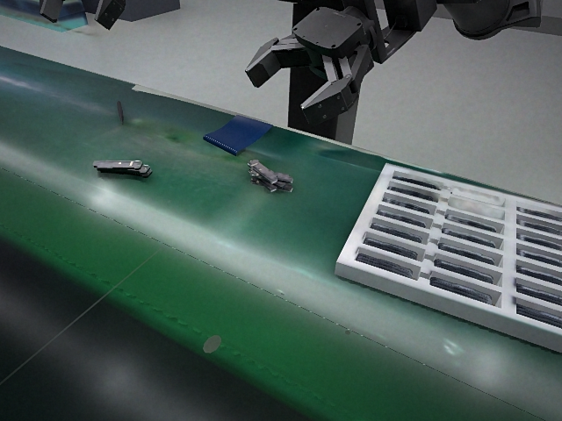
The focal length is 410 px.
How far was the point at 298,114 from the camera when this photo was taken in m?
1.128

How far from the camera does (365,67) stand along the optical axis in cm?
41.6

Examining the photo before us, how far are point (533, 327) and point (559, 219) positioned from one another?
0.783 ft

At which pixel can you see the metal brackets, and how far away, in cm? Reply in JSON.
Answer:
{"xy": [118, 164], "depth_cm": 65.7}

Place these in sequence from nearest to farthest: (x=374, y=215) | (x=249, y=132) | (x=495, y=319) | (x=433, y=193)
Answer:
(x=495, y=319) < (x=374, y=215) < (x=433, y=193) < (x=249, y=132)

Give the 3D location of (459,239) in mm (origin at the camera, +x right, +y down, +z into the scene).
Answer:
(234, 39, 536)

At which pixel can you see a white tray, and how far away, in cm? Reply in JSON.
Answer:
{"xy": [422, 217], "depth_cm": 57.5}

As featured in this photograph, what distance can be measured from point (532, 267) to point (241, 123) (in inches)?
22.22

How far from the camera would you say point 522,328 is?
435mm

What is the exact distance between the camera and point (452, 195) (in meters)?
0.617

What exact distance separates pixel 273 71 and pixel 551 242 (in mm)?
431

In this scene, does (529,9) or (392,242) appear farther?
(529,9)

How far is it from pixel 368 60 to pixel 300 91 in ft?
2.255

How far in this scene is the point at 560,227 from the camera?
1.868 ft

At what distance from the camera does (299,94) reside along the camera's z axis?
42.98 inches

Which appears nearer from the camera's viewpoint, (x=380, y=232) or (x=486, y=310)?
(x=486, y=310)

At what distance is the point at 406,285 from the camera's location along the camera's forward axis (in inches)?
18.52

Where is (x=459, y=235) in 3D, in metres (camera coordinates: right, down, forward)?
(0.243, 0.034, 0.555)

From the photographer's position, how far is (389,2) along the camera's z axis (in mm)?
464

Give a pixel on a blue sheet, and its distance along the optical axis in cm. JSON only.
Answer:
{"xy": [246, 131], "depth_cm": 80.8}
